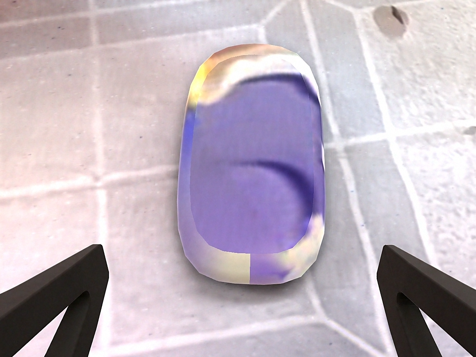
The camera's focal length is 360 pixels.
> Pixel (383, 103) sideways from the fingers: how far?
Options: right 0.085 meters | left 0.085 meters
right 0.085 meters
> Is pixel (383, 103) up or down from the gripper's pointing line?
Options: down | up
up
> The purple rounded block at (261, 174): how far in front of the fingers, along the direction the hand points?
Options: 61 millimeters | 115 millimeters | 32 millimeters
61 millimeters
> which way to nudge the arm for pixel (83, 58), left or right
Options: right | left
left
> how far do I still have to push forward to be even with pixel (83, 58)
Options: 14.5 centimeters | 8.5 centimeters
14.5 centimeters
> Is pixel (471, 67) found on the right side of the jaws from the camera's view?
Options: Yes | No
Yes
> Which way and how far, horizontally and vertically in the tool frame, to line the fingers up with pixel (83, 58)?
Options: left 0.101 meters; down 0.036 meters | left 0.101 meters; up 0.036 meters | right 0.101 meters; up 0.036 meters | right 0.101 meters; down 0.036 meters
left 0.101 meters; up 0.036 meters
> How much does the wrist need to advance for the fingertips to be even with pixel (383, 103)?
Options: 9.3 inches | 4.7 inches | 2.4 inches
4.7 inches
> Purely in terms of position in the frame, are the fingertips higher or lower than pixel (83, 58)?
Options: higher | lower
lower
